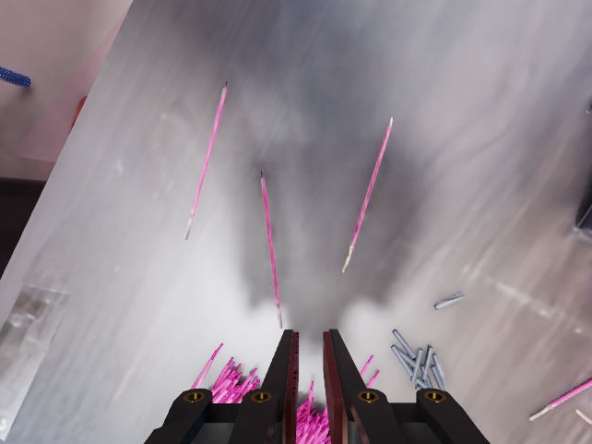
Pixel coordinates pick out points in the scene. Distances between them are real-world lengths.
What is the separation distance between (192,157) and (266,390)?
141 millimetres

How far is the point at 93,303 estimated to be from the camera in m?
0.211

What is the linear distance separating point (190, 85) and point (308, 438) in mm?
209

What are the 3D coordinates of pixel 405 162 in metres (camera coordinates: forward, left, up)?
(0.208, -0.064, 0.035)

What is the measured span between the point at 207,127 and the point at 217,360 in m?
0.136

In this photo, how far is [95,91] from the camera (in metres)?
0.205

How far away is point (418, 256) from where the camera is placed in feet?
0.693

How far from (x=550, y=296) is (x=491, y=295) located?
0.037 metres

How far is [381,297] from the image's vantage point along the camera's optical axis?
8.36 inches

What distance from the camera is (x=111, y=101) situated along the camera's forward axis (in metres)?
0.205

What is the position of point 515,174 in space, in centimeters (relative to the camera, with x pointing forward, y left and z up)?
(20.9, -13.0, 2.8)

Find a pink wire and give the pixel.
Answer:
[280,321]

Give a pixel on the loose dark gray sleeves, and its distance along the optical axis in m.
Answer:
(443,382), 0.212 m

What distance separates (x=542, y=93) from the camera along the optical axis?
20.6cm

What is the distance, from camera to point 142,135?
8.12 inches

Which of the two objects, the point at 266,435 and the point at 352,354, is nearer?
the point at 266,435

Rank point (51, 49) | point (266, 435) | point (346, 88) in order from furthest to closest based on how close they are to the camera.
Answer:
1. point (51, 49)
2. point (346, 88)
3. point (266, 435)

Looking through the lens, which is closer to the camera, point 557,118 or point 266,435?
point 266,435

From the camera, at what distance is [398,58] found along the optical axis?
0.672 feet
